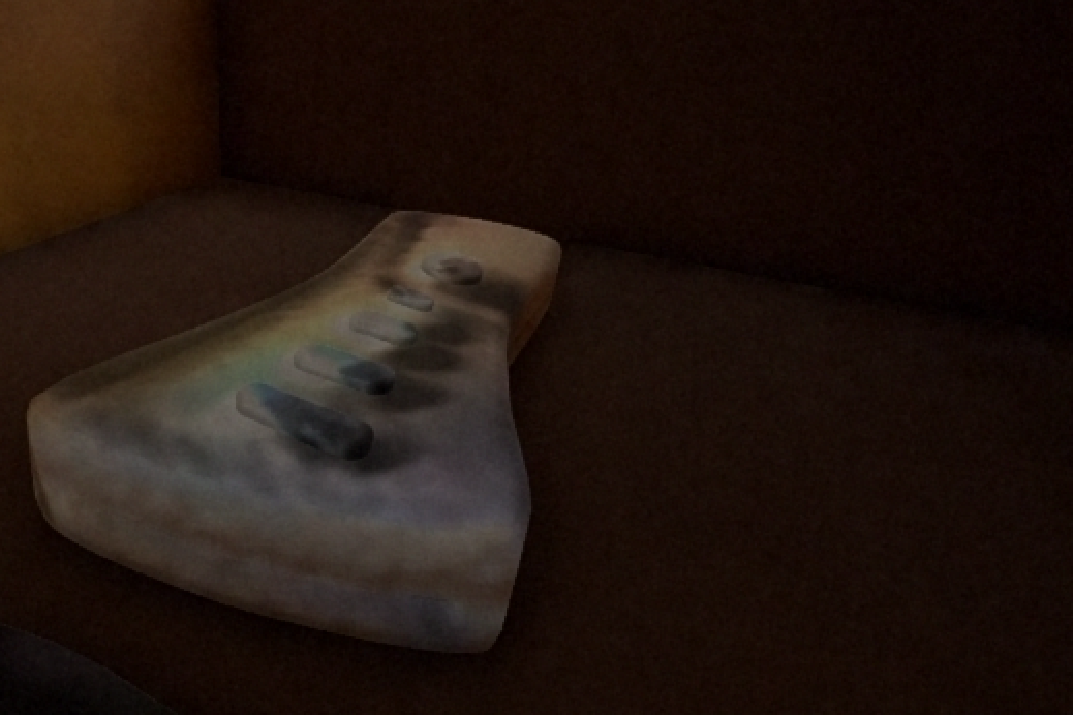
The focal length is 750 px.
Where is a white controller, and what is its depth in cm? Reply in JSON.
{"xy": [356, 470], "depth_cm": 8.5}
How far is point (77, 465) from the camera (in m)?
0.090
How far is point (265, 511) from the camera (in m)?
0.083
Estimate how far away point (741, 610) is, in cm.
10.1
